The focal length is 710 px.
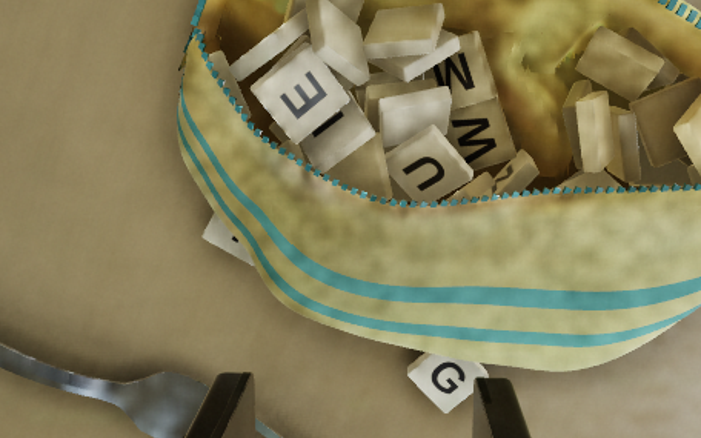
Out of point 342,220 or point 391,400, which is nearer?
point 342,220

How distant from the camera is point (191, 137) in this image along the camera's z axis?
189 millimetres

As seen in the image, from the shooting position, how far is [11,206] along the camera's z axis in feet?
0.749

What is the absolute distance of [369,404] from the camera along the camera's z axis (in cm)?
23.7

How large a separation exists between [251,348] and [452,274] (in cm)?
8.3

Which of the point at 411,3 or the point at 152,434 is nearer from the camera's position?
the point at 411,3

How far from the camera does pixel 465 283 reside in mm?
184

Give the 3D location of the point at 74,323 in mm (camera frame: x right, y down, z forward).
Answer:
(-89, 34, 237)

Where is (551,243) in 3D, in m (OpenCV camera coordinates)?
(0.051, 0.006, 0.180)

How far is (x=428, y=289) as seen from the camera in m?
0.184

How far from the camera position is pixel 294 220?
0.182m

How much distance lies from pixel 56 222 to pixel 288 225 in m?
0.089

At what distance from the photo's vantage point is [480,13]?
0.188 meters

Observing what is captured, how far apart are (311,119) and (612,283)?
8.9cm

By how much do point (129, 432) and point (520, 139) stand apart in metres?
0.161

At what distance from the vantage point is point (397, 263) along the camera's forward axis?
182 millimetres

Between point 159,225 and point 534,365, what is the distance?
12.2 centimetres

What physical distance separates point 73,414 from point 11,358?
1.25 inches

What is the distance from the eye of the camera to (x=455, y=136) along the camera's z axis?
0.202 meters

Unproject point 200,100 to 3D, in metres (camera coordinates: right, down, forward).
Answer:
(-0.038, -0.030, 0.182)
